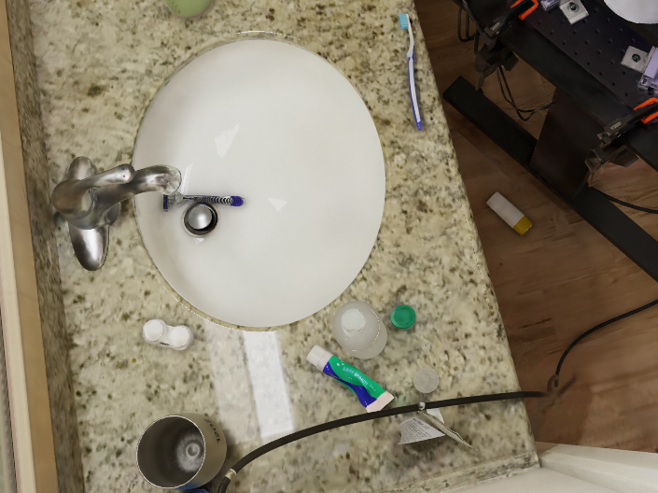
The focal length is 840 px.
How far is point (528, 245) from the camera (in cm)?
196.7
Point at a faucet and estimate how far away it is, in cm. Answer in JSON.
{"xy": [73, 198], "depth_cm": 103.7}
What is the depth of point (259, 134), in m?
1.310
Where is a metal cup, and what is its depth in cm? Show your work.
Pixel: (183, 465)
Opposite edges: (136, 451), (226, 451)
Apparent size = 226 − 136 = 90 px
Actual size ≈ 10.5 cm
Depth = focal length × actual size / apparent size = 840 × 10.5 / 90 = 98.0 cm
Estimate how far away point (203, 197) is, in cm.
129.0
